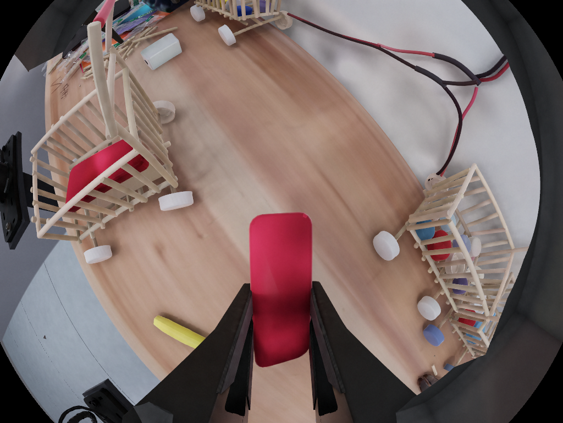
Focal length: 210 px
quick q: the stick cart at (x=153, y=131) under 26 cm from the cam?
yes
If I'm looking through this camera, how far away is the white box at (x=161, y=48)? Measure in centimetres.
about 18.7 cm
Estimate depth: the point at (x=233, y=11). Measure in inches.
about 6.7 in
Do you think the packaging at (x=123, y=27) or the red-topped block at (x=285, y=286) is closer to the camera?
the red-topped block
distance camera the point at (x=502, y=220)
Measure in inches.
about 5.4 in
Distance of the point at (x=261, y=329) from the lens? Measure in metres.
about 0.085 m
